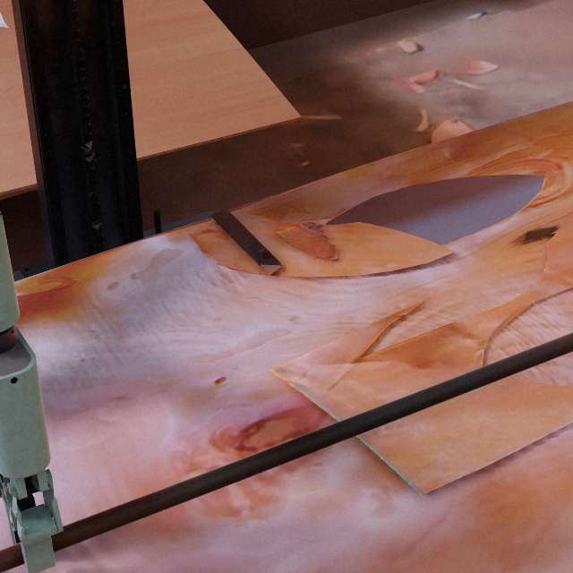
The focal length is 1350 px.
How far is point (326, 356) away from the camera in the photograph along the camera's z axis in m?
1.32

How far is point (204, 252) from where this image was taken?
150.9cm

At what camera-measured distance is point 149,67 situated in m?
2.74

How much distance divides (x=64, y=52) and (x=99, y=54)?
53 mm

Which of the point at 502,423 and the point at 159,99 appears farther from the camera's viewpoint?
the point at 159,99

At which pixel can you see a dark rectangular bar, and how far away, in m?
(247, 246), 1.503 m

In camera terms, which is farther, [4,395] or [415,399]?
[415,399]

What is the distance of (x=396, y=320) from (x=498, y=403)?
0.523 ft

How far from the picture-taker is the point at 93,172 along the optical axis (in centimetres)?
191.5

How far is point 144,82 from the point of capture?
2694 millimetres

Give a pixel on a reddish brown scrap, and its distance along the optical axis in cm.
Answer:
(303, 242), 150.9 cm

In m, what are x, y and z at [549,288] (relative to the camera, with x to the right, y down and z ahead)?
(0.274, 0.002, 1.407)

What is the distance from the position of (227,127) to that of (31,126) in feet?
2.49

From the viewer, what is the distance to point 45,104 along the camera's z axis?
181.1cm

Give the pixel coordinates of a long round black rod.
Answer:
(94, 526)

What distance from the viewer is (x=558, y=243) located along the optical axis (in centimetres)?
148.0

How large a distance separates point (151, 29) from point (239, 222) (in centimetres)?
142.6

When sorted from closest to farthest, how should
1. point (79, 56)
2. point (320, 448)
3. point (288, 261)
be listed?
1. point (320, 448)
2. point (288, 261)
3. point (79, 56)

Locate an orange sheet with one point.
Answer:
[326,386]

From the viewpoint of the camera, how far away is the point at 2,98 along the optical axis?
2635 mm

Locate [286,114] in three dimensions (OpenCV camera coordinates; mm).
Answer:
(1, -333, 2609)
